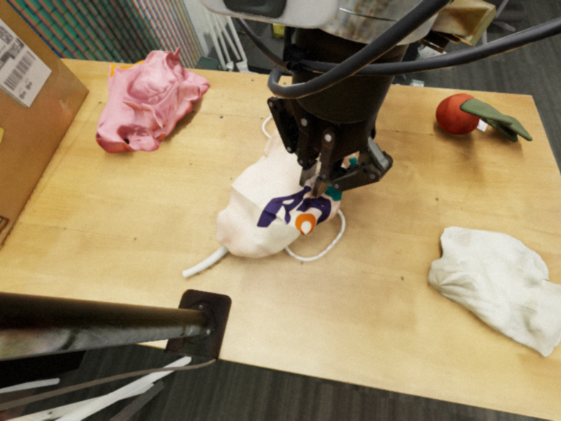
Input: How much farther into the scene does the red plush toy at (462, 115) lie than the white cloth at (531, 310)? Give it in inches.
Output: 4.6 inches.
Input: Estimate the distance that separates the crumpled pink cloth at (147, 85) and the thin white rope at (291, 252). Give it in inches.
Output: 17.1 inches.
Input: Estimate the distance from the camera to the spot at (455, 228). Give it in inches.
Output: 14.1 inches.
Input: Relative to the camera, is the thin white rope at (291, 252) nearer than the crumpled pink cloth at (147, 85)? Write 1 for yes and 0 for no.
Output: 1
